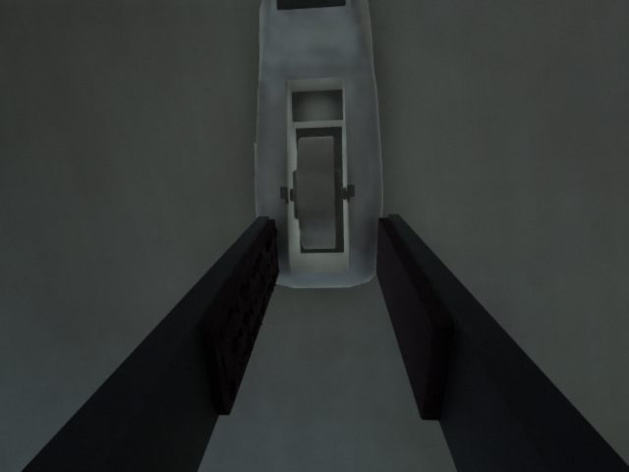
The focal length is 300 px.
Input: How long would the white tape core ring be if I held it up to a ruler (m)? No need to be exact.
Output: 0.04 meters
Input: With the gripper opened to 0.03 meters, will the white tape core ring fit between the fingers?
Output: Yes
